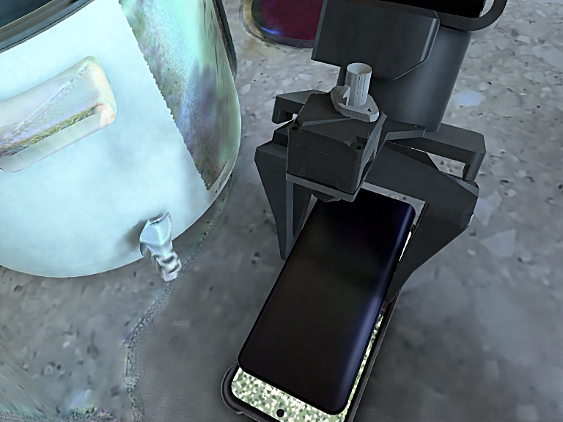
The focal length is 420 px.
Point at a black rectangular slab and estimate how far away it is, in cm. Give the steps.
Pixel: (313, 308)
Endpoints: (285, 393), (384, 195)
Size in the image = √((384 - 285)² + (393 - 195)²) = 221 px
True size ≈ 13.9 cm
Depth = focal length · true size / size in the image = 420 · 13.9 / 221 = 26.4 cm
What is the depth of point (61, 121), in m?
0.17
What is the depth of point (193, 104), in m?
0.26
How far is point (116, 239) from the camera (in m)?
0.28
